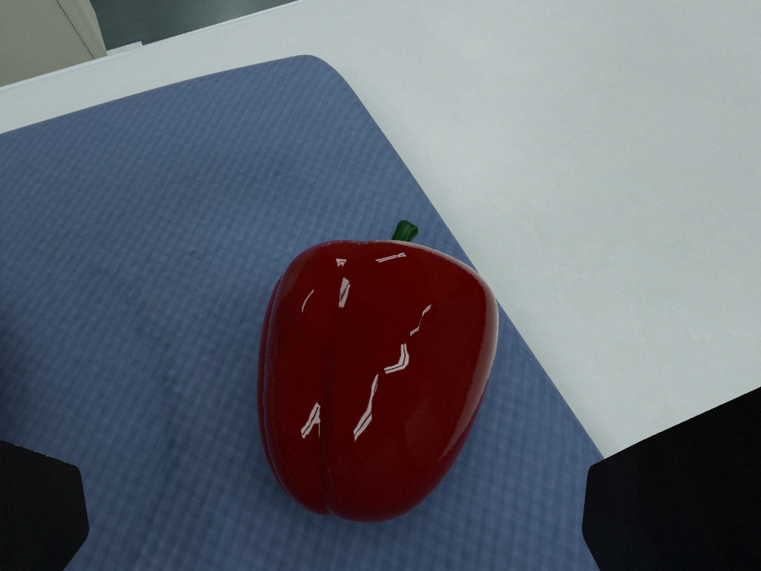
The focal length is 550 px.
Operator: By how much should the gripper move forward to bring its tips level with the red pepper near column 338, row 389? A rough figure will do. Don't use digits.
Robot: Three inches.
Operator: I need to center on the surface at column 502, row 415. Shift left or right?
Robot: Right.
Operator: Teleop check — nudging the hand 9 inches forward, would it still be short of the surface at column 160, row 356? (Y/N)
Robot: N.
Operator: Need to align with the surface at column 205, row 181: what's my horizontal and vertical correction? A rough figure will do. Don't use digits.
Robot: Left by three inches; up by one inch.
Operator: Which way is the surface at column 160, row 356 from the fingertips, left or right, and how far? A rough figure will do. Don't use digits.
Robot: Left by three inches.
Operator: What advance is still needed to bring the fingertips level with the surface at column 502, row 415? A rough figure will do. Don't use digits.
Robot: Five inches.
